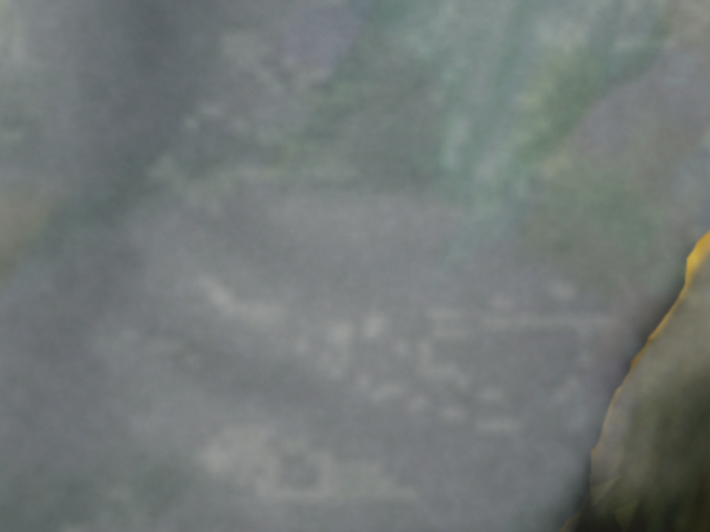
What's the z-distance of the spot at (534, 512) from the camera, in cm? Answer in JSON.
Answer: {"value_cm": 13.2}
what depth is the spot at (73, 13) at
Use cm. Answer in JSON.
Answer: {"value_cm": 14.3}
The spot at (616, 249) is how far from the camera, in cm? Answer in JSON.
Answer: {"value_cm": 13.9}
